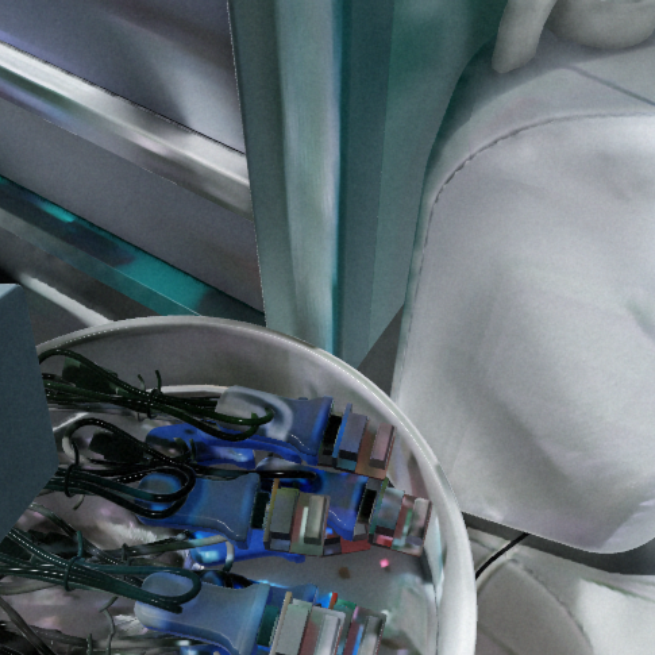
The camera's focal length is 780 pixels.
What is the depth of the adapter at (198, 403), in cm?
40.8
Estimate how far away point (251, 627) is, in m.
0.33
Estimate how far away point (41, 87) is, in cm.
48.0
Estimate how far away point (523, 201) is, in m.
0.39
